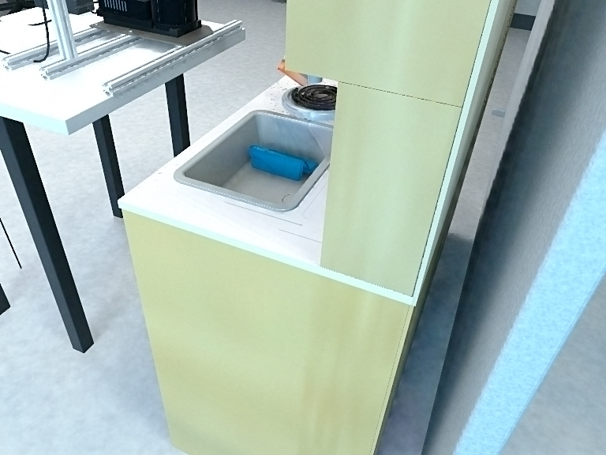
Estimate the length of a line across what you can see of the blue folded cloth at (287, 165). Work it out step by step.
True span: about 10.7 cm
Endpoints: (250, 155), (311, 172)
Span in pixels = sqrt((311 - 250)^2 + (172 - 155)^2) = 63 px
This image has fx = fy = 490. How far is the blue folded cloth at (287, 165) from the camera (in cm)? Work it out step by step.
Depth = focal length * true span / span in pixels = 490 * 10.7 / 63 = 83.2 cm
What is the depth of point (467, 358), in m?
0.65
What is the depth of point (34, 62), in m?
0.87
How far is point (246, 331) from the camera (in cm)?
67.0
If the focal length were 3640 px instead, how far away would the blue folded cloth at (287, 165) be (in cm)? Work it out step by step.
Depth = focal length * true span / span in pixels = 3640 * 10.7 / 63 = 618.2 cm
